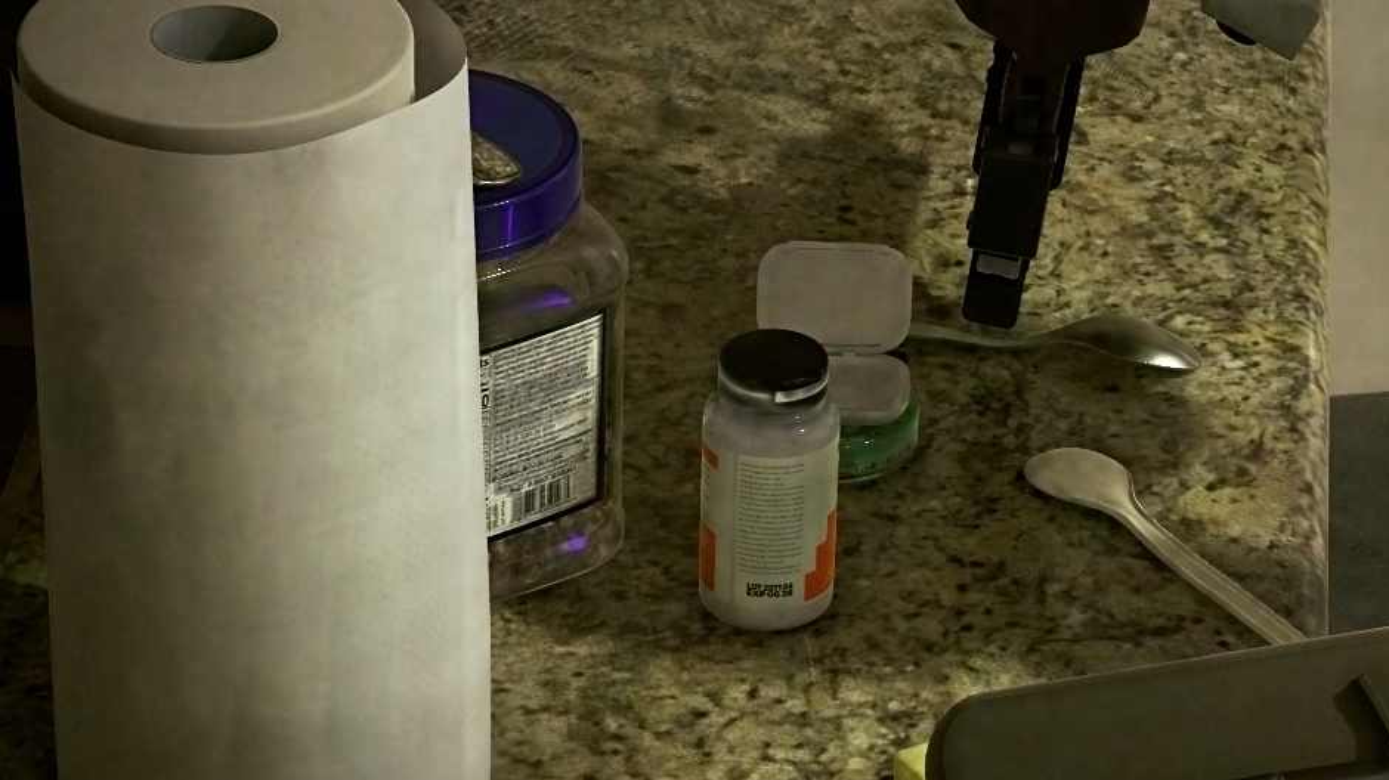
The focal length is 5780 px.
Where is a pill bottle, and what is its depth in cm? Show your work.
Location: (754, 544)
Opposite edges: (700, 507), (836, 512)
Apparent size = √((836 − 700)² + (512 − 507)²) = 136 px
Real size ≈ 5.0 cm
Depth = focal length × real size / apparent size = 5780 × 5.0 / 136 = 212.5 cm
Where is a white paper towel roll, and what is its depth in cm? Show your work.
Location: (173, 287)
Opposite edges: (41, 472), (482, 454)
Apparent size = √((482 − 41)² + (472 − 454)²) = 441 px
Real size ≈ 15.0 cm
Depth = focal length × real size / apparent size = 5780 × 15.0 / 441 = 196.6 cm
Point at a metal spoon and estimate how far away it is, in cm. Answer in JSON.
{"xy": [1174, 350], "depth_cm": 230.3}
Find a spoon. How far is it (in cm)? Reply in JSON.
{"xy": [1103, 491], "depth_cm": 220.9}
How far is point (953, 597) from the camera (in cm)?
216.0
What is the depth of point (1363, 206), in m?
3.159
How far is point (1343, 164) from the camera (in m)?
3.147
